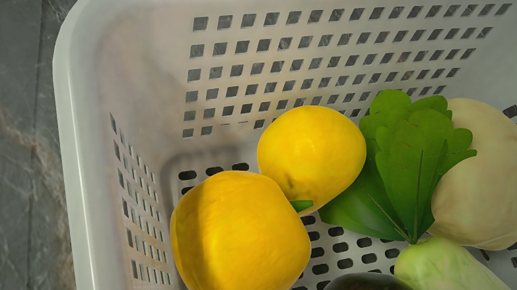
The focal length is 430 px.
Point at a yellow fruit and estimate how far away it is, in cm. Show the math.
Pixel: (255, 233)
Endpoints: (170, 238), (310, 244)
Size in pixels = √((310 - 170)² + (244 - 238)²) = 140 px
True size ≈ 6.2 cm
Depth = focal length · true size / size in pixels = 430 · 6.2 / 140 = 19.0 cm
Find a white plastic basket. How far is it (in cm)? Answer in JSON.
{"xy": [124, 72], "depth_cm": 16.6}
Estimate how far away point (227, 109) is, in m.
0.27
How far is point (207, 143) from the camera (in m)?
0.24
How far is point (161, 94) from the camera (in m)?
0.20
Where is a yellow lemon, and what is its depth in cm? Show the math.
Pixel: (308, 141)
Endpoints: (278, 117), (345, 189)
Size in pixels = √((345 - 278)² + (189 - 117)²) = 98 px
True size ≈ 5.0 cm
Depth = focal length · true size / size in pixels = 430 · 5.0 / 98 = 21.9 cm
